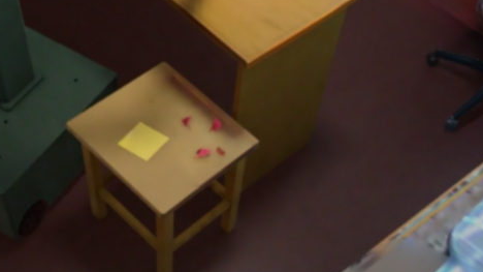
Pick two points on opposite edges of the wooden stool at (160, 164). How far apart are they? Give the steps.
Physical span ≈ 46.4 cm
Edge pixels: (115, 210), (218, 106)
Span in the image = √((218 - 115)² + (210 - 106)²) = 146 px
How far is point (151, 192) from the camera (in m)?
1.899
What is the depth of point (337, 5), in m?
1.966
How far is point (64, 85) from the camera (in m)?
2.284
